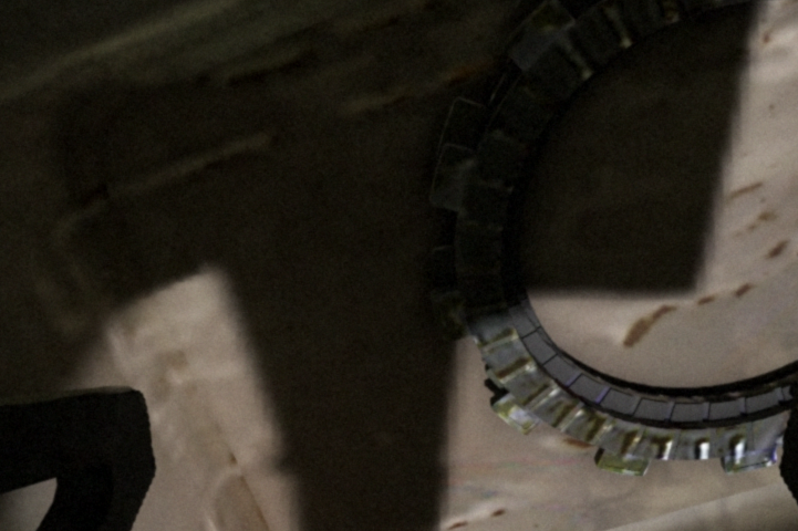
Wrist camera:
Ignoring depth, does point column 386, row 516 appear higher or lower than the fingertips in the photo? lower
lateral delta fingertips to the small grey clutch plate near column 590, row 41 right: 23 millimeters
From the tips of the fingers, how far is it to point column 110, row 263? about 88 millimeters
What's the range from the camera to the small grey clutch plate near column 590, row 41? about 119 millimeters
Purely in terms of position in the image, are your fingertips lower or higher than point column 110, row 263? lower
